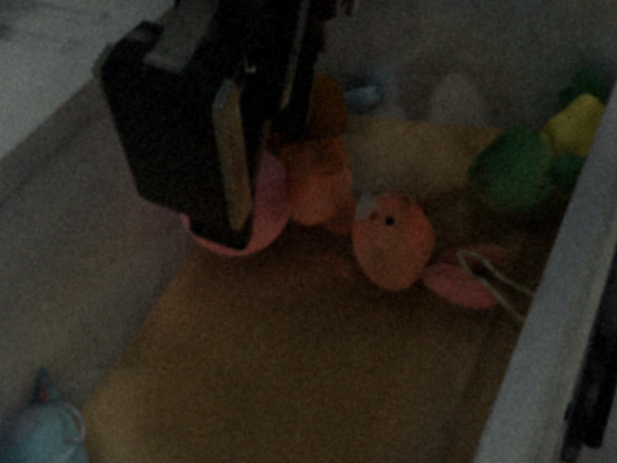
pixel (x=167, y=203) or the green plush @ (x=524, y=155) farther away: The green plush @ (x=524, y=155)
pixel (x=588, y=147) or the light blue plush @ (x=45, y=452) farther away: Pixel (x=588, y=147)
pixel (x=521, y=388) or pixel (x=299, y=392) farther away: Pixel (x=299, y=392)
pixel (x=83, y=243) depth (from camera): 265mm
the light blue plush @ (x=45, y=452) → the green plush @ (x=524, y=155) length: 188mm
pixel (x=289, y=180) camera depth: 300mm
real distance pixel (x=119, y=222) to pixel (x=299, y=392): 89mm
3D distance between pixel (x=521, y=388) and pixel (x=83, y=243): 161mm
